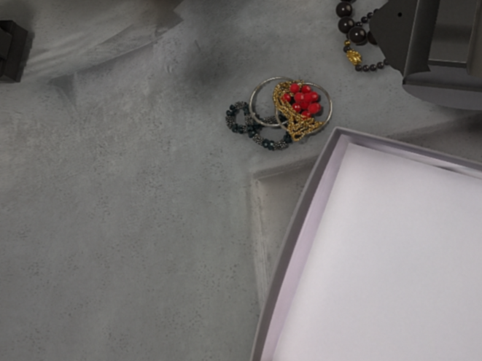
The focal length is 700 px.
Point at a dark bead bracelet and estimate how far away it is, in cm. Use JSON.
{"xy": [254, 134], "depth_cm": 62.2}
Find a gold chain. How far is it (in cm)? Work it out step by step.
Position in the image: (307, 96)
Opposite edges: (283, 114), (317, 96)
Span in pixels = √((317 − 283)² + (114 − 96)²) = 38 px
Real span ≈ 3.3 cm
Depth = focal length × real span / span in pixels = 700 × 3.3 / 38 = 60.8 cm
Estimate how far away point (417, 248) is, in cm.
54.0
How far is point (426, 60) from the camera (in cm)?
36.1
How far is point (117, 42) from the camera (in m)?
0.739
